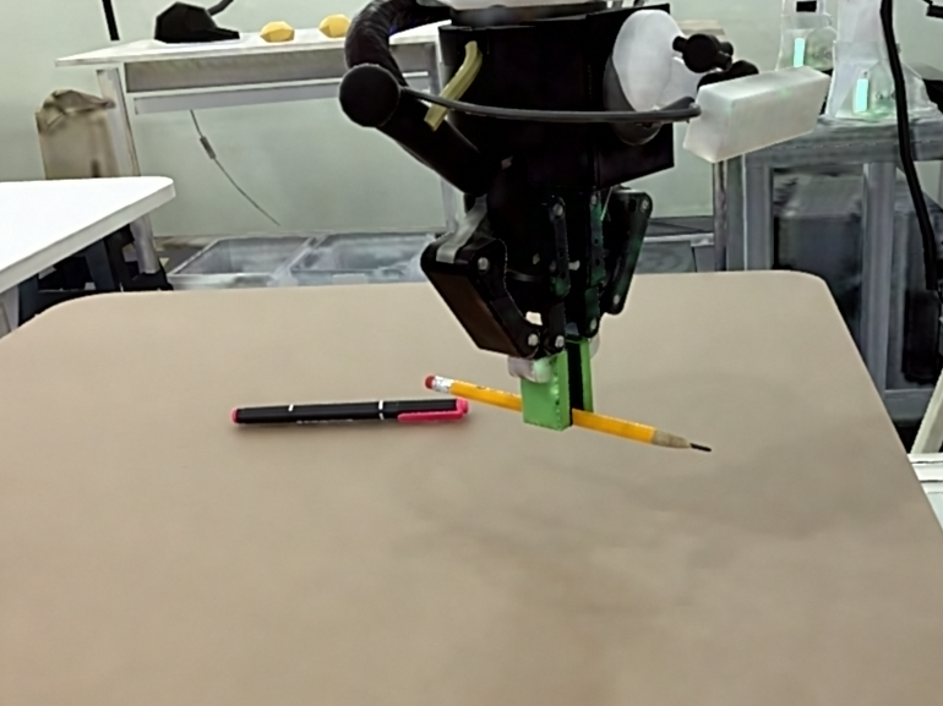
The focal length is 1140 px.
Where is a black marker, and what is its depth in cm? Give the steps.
Pixel: (281, 412)
Edge pixels: (231, 416), (397, 409)
Size in the image = sqrt((397 - 231)^2 + (416 - 409)^2) = 166 px
Physical size: about 9.4 cm
Depth = focal length * physical size / size in the image = 1140 * 9.4 / 166 = 64.6 cm
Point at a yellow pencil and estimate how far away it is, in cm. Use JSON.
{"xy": [636, 431], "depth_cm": 49.5}
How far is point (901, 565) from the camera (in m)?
0.477
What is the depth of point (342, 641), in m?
0.443
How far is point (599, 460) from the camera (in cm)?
58.4
